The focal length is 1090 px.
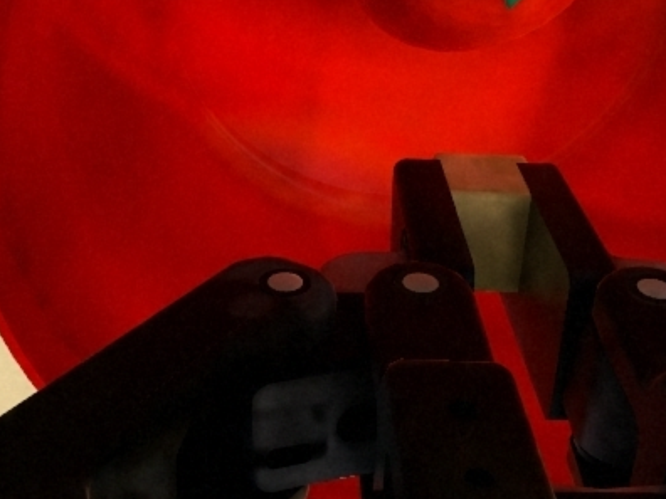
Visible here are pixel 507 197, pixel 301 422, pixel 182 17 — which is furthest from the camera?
pixel 182 17

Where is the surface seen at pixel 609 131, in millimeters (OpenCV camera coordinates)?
(55, -23, 221)

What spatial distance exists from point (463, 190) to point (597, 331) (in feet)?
0.110

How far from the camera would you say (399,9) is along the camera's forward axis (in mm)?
167

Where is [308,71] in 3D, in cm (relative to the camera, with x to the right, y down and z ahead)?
(-0.5, -3.4, 21.1)

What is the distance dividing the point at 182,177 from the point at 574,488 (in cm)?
12.1

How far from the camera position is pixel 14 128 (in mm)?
148

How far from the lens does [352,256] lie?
139 mm

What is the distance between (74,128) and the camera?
17.0 centimetres

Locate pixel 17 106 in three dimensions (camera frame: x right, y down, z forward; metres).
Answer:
(-0.043, -0.020, 0.148)

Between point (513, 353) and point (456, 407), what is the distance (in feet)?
0.368

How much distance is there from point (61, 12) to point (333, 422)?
76mm

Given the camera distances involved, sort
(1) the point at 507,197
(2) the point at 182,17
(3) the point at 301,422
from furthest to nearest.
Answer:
(2) the point at 182,17 → (1) the point at 507,197 → (3) the point at 301,422

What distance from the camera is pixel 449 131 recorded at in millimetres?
221

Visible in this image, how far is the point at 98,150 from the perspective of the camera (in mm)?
178

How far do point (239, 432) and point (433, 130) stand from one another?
115 millimetres

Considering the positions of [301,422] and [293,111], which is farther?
[293,111]

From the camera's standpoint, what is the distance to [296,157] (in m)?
0.222

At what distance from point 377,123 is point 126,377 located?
0.413 feet

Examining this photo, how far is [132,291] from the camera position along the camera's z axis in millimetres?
177

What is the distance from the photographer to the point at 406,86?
214 millimetres

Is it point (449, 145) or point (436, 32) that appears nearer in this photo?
point (436, 32)
